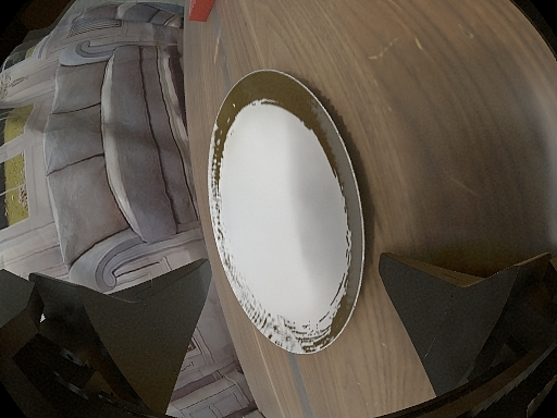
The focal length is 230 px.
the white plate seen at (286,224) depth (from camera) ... 175 mm
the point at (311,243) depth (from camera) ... 152 mm
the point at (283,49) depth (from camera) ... 146 mm
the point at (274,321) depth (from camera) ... 215 mm
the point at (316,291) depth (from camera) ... 155 mm
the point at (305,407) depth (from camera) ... 200 mm
